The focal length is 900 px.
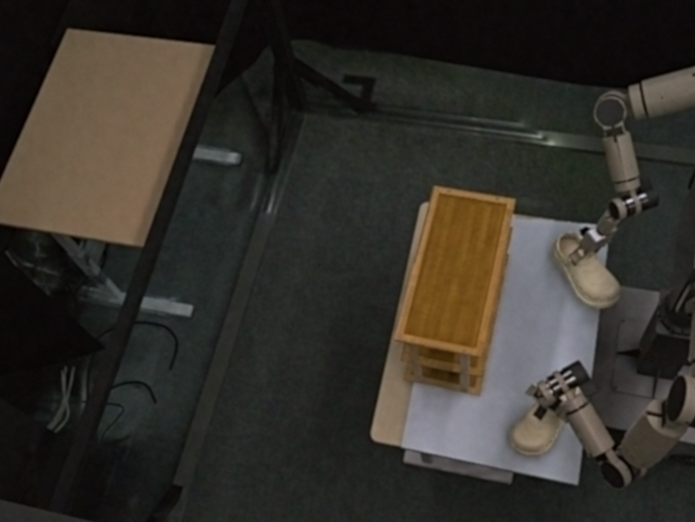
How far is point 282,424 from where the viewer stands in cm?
329.2

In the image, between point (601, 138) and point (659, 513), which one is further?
point (601, 138)

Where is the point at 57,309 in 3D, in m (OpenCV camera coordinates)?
(-1.000, 0.168, 3.092)

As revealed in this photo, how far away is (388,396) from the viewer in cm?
265.1

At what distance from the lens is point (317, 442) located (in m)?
3.245

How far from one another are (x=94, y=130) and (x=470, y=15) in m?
1.529

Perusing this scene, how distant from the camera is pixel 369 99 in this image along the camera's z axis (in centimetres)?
385.9

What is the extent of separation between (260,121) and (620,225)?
1564mm

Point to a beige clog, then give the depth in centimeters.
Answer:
[592, 272], 260.7 centimeters

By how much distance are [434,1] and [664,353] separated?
5.523 ft

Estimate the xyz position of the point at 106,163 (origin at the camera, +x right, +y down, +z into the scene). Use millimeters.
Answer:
(-804, -326, 3004)

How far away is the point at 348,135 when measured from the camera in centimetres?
379.4

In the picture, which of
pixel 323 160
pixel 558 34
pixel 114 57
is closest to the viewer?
pixel 114 57

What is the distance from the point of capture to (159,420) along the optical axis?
3.358 metres

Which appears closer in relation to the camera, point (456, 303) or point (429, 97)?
point (456, 303)

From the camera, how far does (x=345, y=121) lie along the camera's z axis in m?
3.820

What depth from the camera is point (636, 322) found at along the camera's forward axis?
9.734 ft

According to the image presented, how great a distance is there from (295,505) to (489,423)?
929 millimetres
